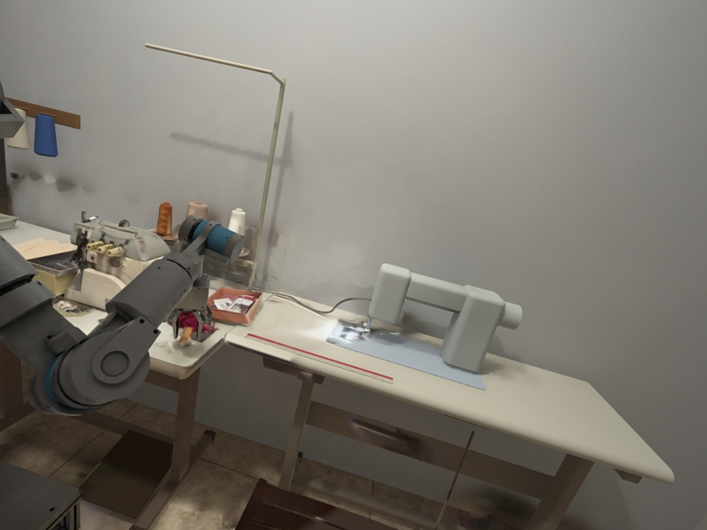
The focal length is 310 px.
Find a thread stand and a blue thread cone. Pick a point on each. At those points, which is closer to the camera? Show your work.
Thread stand: at (275, 129), depth: about 102.7 cm
Blue thread cone: at (43, 142), depth: about 117.8 cm
Compare the depths: 102.7 < 117.8
Closer: thread stand
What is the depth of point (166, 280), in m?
0.465
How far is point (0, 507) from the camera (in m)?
0.761
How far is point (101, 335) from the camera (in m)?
0.301
